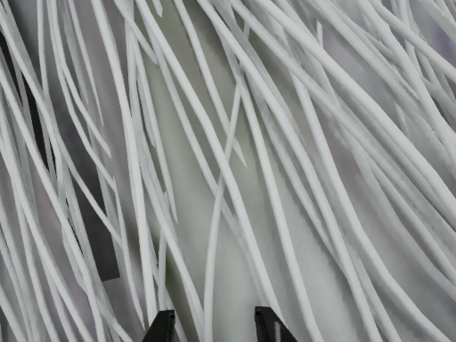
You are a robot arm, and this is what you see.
Query: Ignoring left-right and up-down, how far ahead of the fingers along the gripper's pointing direction is the surface at (106, 317)? Use inches. Leave out the unit.
Result: 1.4
Query: Ignoring left-right and up-down, how far ahead of the fingers along the gripper's pointing direction is the surface at (294, 114)? Use inches. Leave out the unit.
Result: 2.5
Query: Ignoring left-right and up-down, how far ahead of the fingers along the gripper's pointing direction is the surface at (162, 309)? Use inches. Leave out the unit.
Result: 1.3
Query: Where does the surface at (162, 309) sit laterally compared with the fingertips? Use inches. Leave out the unit. Positive means right.
Result: -0.8
Query: Please report the left/right offset of the surface at (294, 114) from the gripper. Use inches. Leave out the unit. Count right as positive.
Result: +1.3
Query: What is the lateral distance, with direction, from the gripper tips to the surface at (106, 317)? Use inches. Leave out the unit. Positive means right.
Result: -1.9
